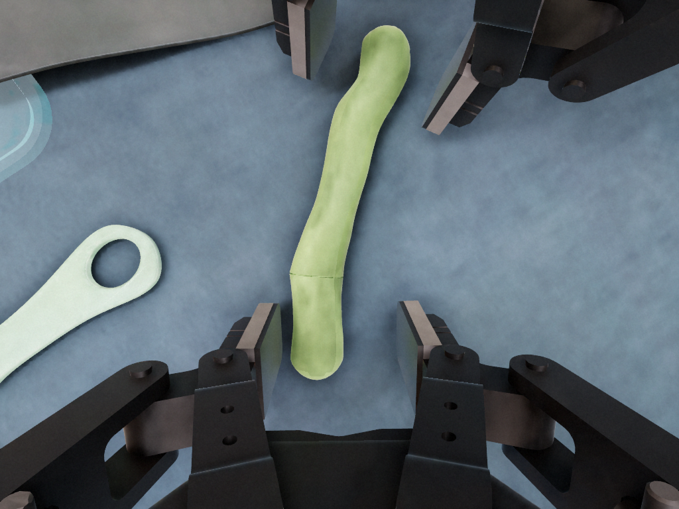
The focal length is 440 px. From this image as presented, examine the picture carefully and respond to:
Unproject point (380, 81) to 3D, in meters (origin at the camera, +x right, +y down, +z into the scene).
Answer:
(0.014, -0.059, 0.151)

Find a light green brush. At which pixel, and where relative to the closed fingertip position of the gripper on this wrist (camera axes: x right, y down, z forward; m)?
[19,341], offset (-0.115, 0.004, 0.007)

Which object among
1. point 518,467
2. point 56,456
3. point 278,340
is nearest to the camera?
point 56,456

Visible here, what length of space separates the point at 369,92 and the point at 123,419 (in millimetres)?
121

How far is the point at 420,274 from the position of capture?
166mm

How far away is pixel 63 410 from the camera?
0.091 meters

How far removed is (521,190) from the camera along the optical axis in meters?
0.166

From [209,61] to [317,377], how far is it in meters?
0.123

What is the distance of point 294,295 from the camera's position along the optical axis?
15.2cm

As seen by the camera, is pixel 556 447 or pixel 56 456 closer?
pixel 56 456

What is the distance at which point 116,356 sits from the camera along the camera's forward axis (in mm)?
165

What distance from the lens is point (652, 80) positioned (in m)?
0.167

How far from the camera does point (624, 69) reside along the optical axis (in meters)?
0.094

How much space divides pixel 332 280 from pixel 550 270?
83 mm

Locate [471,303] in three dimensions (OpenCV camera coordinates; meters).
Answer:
(0.050, 0.019, 0.166)

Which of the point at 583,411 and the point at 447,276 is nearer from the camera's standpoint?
the point at 583,411

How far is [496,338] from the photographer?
6.54 inches

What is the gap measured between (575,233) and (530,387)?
9.0cm
